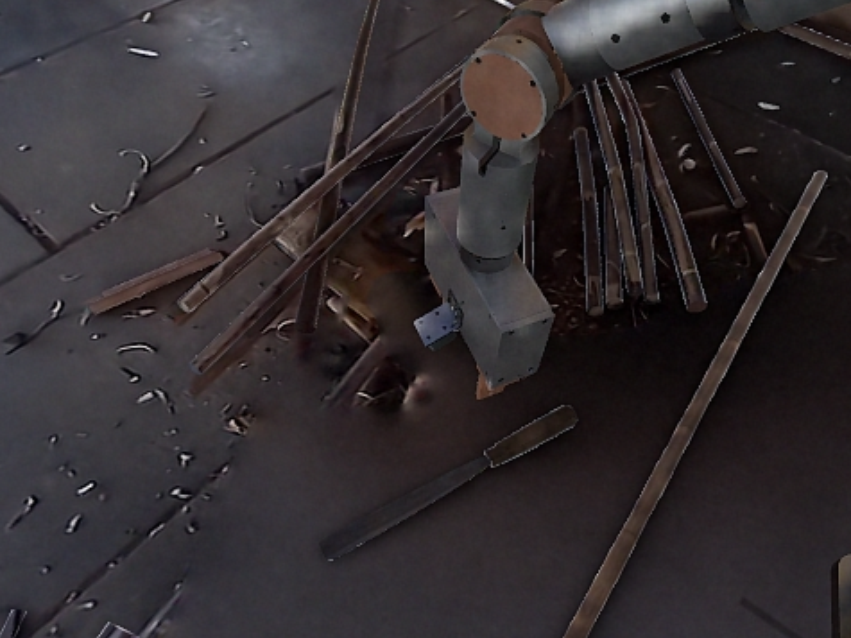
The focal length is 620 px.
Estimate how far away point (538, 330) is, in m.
0.462
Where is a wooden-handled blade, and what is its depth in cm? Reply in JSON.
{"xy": [330, 551], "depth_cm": 67.5}
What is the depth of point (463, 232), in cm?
44.1
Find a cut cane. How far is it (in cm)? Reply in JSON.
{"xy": [722, 174], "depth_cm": 102.9}
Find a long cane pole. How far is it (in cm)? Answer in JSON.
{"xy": [214, 282], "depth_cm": 80.1}
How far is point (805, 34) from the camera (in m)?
1.282
